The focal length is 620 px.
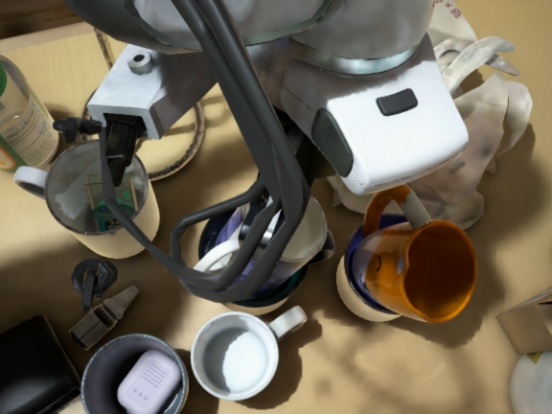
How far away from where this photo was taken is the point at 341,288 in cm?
63.1

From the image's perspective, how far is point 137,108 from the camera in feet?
0.970

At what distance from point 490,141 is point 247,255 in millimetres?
501

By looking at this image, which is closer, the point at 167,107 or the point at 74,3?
the point at 74,3

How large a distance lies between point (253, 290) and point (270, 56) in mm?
157

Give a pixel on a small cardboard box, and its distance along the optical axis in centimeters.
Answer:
(526,324), 59.7 centimeters

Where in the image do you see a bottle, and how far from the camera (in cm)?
[1, 132], 57.2 cm

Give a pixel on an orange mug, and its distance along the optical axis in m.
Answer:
(425, 263), 0.583 m

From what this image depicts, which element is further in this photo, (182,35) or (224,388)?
(224,388)

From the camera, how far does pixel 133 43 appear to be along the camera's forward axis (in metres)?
0.230

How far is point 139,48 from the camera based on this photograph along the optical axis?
1.067ft

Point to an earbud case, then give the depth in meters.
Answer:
[151,372], 0.595 meters

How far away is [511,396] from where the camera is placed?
626 mm

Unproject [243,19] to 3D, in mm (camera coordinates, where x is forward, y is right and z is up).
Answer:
(221, -11, 66)

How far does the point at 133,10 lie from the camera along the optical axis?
0.207 metres

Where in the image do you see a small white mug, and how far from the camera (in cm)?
(233, 340), 62.9 cm

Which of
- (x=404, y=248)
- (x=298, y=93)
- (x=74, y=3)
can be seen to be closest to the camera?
(x=74, y=3)

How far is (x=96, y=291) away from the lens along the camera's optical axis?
0.191m

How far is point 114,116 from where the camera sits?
0.995 feet

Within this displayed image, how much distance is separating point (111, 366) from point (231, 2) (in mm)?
460

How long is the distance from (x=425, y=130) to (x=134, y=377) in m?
0.416

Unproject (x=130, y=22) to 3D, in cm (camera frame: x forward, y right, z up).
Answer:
(21.2, -4.9, 6.3)
